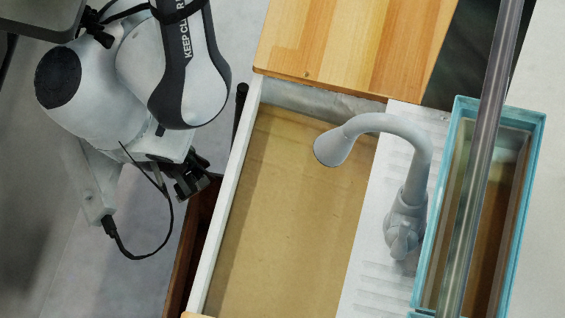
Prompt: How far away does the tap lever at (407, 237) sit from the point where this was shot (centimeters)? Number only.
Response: 238

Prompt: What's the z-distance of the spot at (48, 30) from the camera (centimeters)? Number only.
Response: 239

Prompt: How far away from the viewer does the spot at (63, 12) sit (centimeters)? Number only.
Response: 240

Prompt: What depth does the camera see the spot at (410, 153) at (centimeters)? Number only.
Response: 250

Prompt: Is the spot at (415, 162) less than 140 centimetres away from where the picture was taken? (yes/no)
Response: No

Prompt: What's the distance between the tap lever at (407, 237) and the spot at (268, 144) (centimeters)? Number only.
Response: 28

